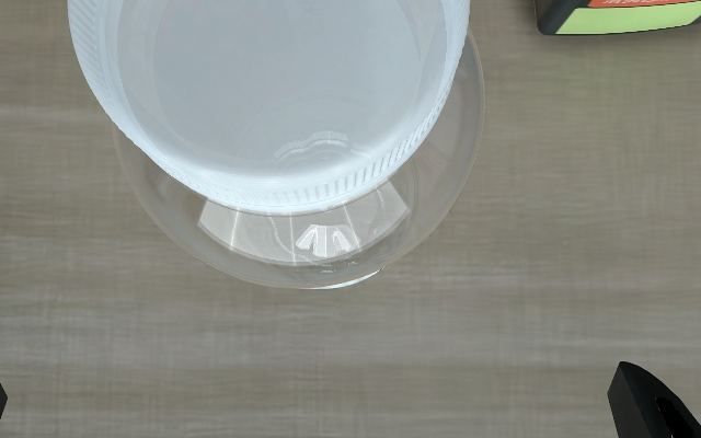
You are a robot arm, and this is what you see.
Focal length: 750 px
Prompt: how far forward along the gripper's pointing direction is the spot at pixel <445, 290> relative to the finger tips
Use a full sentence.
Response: The forward distance from the fingertips along the gripper's axis to the spot at pixel <445, 290> is 4.3 inches.

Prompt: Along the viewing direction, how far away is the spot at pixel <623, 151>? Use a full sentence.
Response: The camera is separated from the spot at pixel <623, 151> by 10.7 inches.

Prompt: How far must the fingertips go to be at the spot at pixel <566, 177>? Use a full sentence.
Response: The distance from the fingertips to the spot at pixel <566, 177> is 6.7 inches.

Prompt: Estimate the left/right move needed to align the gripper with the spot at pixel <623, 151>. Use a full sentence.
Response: Measured left/right from the fingertips, the spot at pixel <623, 151> sits 4.2 inches right.

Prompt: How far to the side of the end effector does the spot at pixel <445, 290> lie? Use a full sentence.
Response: The side offset from the fingertips to the spot at pixel <445, 290> works out to 1.6 inches right.

